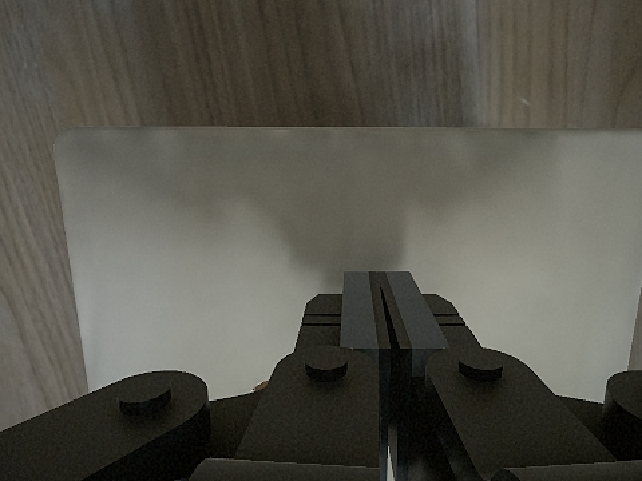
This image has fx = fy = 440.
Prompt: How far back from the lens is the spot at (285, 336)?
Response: around 119mm

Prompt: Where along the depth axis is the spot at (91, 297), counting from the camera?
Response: around 118mm

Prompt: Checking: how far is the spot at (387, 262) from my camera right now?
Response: around 113mm

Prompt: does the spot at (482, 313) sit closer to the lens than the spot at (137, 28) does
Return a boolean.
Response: true

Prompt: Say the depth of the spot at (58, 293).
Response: around 240mm

